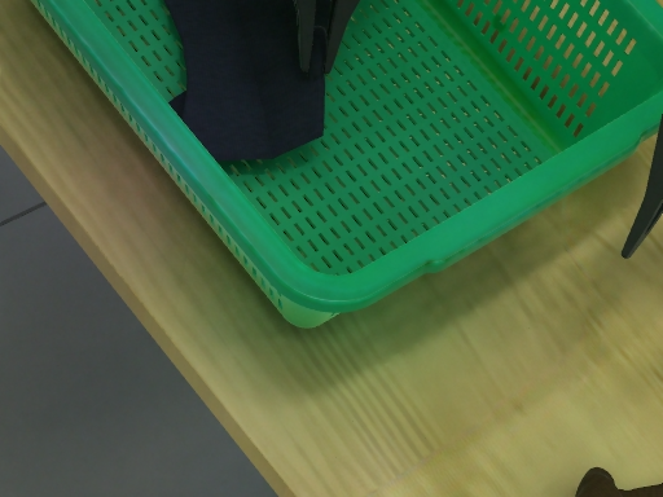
the surface at (157,475) to the green plastic basket at (642,92) dist = 0.85 m
the surface at (623,123) to the surface at (231,471) dist = 0.88 m
the surface at (650,144) to the surface at (149,368) dist = 0.81 m
the surface at (11,353) to the surface at (183,324) dist = 0.83 m
